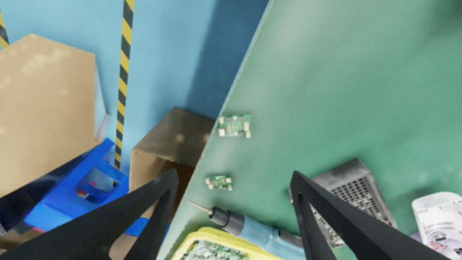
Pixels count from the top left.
Depth-wise, of the blue electric screwdriver and the cardboard box seen at (29, 107), the nearer is the blue electric screwdriver.
The longest measurement of the green circuit board seen at (226, 128) is around 3 cm.
